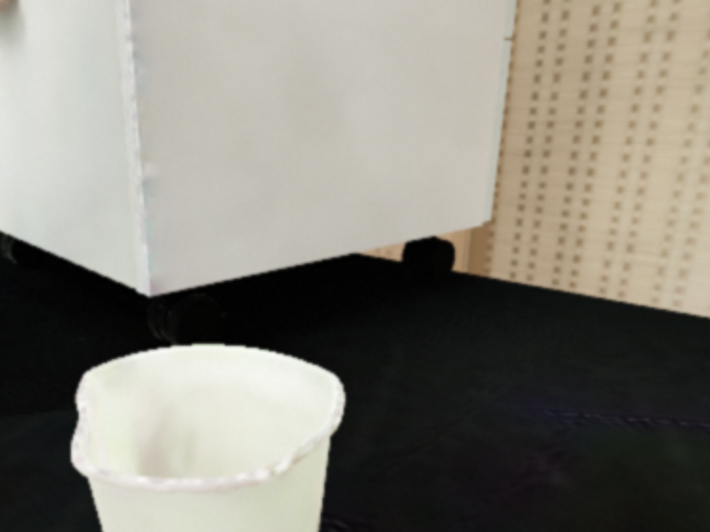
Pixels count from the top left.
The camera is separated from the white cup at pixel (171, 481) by 4.2 inches.
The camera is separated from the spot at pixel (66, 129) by 14.5 inches.
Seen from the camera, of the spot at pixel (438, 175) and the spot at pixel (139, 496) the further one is the spot at pixel (438, 175).
